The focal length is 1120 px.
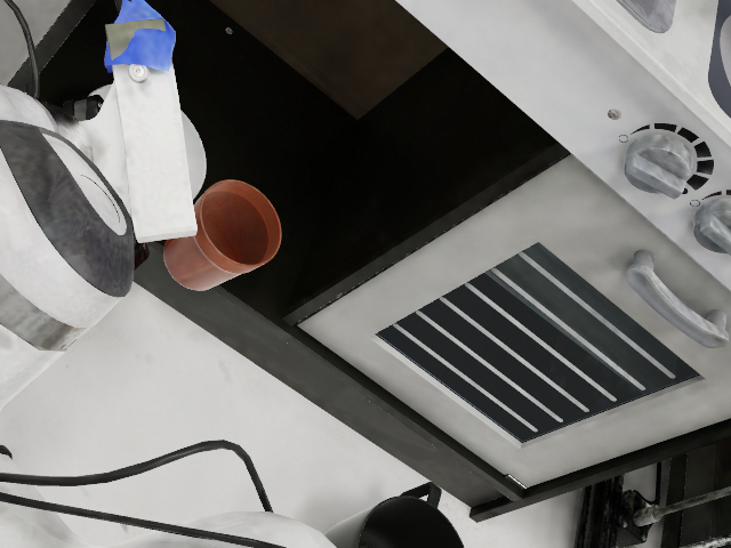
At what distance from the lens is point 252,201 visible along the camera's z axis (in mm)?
922

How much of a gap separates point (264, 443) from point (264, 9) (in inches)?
16.17

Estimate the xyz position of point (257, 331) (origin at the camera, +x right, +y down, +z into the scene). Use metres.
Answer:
(-0.097, 0.052, 1.007)

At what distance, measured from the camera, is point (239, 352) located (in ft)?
3.416

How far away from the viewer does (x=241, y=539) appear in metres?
0.476

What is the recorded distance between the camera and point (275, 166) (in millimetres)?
1052

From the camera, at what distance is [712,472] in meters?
1.288

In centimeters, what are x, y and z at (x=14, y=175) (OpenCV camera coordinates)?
(-17.7, -5.0, 56.6)

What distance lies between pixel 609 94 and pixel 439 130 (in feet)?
0.825

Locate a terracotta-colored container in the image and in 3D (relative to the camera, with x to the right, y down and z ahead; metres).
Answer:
(198, 260), at (-0.133, -0.010, 0.892)

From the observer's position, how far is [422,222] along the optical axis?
852 mm

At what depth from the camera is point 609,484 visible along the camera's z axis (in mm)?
1231

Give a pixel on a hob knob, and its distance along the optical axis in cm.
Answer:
(653,155), 71.0 cm

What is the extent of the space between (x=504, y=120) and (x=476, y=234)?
3.46 inches

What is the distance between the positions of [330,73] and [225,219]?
240mm

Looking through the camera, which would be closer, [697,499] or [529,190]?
[529,190]

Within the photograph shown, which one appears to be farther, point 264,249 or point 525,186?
point 264,249

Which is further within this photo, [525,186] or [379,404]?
[379,404]

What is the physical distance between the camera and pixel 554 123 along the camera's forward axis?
73.1cm
